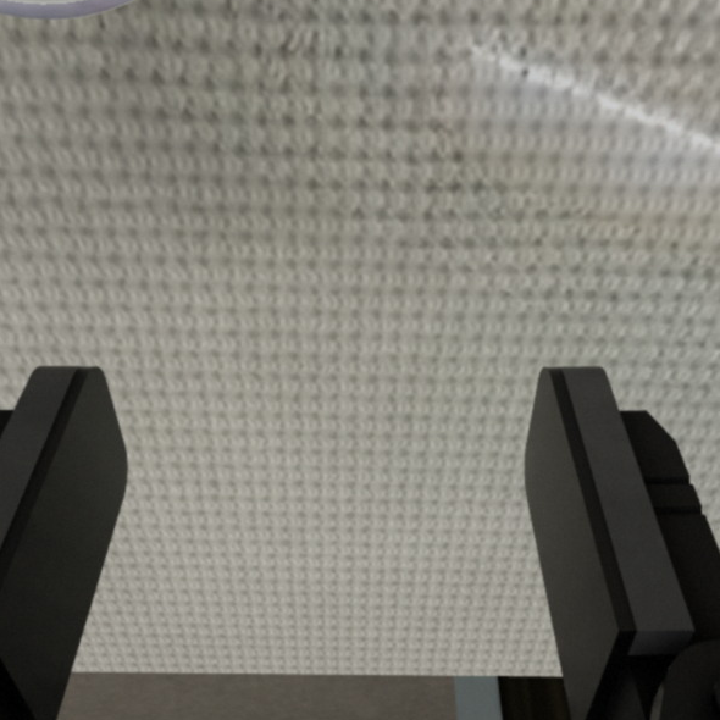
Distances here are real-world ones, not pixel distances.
(1) Tell me the distance between point (71, 376) and point (50, 457).
Solution: 0.5 inches.
(2) Say which is more distant from the camera: point (701, 653) or point (564, 536).
Solution: Point (564, 536).
(3) please estimate depth for point (587, 435)
Solution: 3.5 inches.
(4) From this vantage point, how far off is point (677, 599)?
Solution: 2.9 inches.
(5) Say the depth of point (71, 376).
Solution: 3.8 inches.
(6) What's the z-distance of point (569, 627) from the camera?
Solution: 3.4 inches.
(7) Please give distance of point (587, 435) from point (564, 536).
Solution: 0.5 inches.
(8) How far is it from point (701, 653) over to point (569, 627)?
Solution: 0.8 inches.
